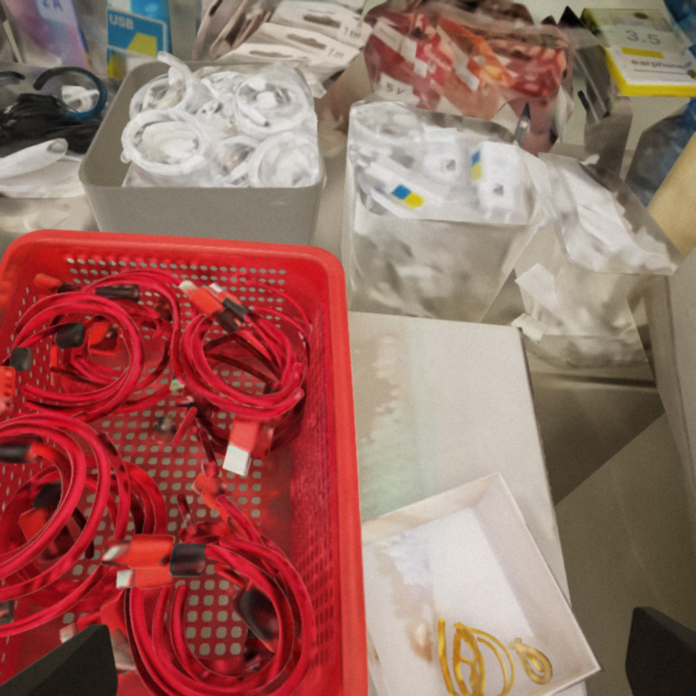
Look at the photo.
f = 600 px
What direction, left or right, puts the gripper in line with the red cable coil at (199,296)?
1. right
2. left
2
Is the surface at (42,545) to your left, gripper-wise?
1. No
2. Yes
2
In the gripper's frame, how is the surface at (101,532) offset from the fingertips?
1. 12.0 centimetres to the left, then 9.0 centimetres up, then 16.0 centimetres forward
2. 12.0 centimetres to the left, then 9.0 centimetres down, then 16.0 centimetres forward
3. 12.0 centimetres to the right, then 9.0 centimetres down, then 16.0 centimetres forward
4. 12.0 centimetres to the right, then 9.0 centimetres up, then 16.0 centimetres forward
2
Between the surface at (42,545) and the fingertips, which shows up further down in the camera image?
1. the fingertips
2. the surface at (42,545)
1
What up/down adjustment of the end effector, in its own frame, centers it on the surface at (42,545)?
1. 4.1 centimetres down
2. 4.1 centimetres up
1
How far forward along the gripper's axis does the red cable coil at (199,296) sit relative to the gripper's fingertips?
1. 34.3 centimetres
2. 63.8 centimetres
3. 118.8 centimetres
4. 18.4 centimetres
4
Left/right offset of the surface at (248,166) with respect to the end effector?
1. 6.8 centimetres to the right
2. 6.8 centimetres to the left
2
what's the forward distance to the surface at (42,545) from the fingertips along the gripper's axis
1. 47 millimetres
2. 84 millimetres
2
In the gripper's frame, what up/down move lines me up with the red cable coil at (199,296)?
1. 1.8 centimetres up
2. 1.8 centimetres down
1
